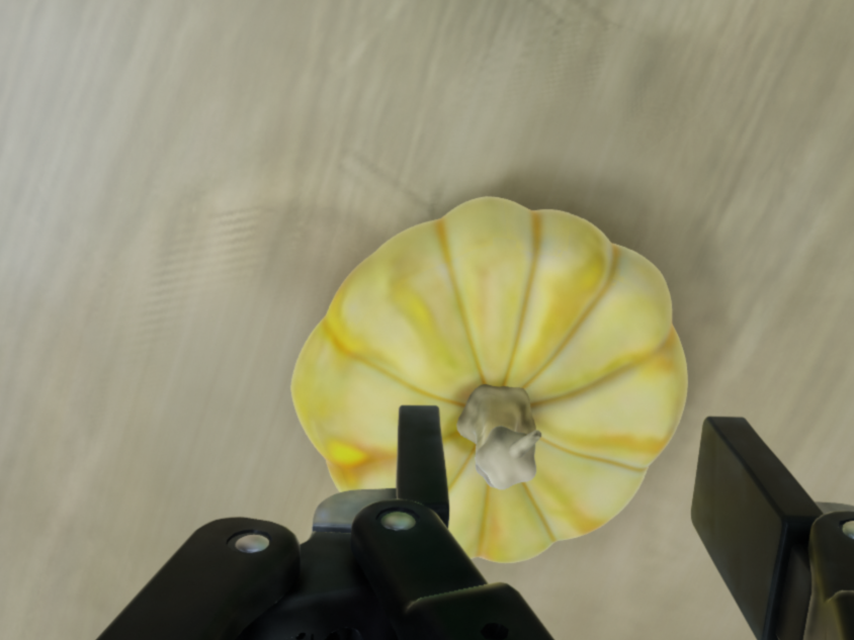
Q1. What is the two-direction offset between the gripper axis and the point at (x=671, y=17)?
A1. right 65 mm; up 69 mm

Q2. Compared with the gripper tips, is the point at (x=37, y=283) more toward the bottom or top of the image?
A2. top

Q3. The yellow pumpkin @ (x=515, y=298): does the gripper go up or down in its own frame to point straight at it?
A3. down

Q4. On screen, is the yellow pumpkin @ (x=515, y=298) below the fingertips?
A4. no

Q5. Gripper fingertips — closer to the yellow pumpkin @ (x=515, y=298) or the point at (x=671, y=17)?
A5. the yellow pumpkin @ (x=515, y=298)

